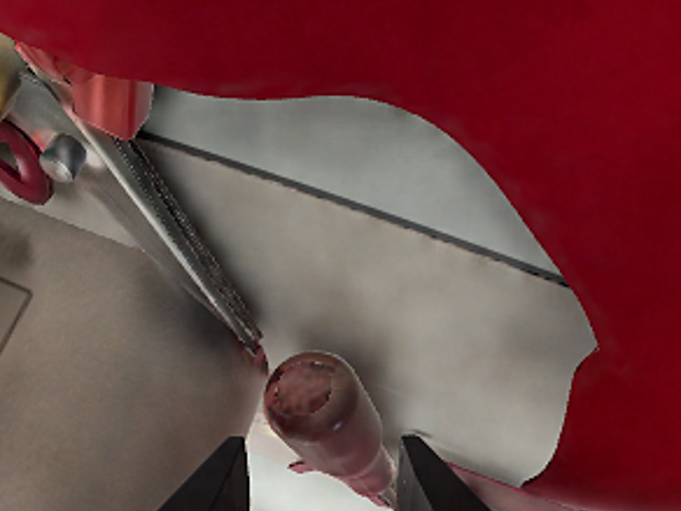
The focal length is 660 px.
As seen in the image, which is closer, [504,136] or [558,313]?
[504,136]

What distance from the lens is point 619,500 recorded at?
98 millimetres

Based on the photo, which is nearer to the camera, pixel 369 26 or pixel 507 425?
pixel 369 26

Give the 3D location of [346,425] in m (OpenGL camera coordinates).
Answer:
(0.001, -0.035, -0.133)

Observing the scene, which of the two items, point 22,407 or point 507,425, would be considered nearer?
point 22,407

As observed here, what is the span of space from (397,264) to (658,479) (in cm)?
5.5

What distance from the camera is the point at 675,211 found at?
0.208ft

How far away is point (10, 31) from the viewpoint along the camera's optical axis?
0.071 m

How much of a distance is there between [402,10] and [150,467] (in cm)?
10.0

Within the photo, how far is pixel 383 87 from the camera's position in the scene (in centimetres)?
6.5

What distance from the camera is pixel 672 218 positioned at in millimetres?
64

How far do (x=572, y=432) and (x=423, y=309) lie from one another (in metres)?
0.039

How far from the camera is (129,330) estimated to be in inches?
5.01

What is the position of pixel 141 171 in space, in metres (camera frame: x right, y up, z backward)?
(-0.031, 0.013, -0.099)

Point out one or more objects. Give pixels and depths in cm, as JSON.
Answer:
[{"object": "reddish tool handle", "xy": [302, 395], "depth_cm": 13.3}]

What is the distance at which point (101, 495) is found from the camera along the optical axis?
4.42 inches

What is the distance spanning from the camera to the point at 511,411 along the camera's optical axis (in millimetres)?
144

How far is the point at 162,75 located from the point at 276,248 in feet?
0.167
